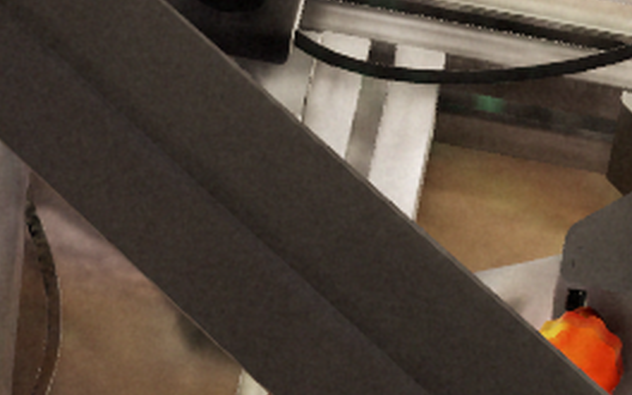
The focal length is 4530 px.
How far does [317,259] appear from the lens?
558mm

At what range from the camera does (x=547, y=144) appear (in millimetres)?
1390

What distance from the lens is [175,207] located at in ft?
1.877

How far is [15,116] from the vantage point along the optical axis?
23.43 inches

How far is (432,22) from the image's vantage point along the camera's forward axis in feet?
4.530

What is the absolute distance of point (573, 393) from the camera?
1.791 ft
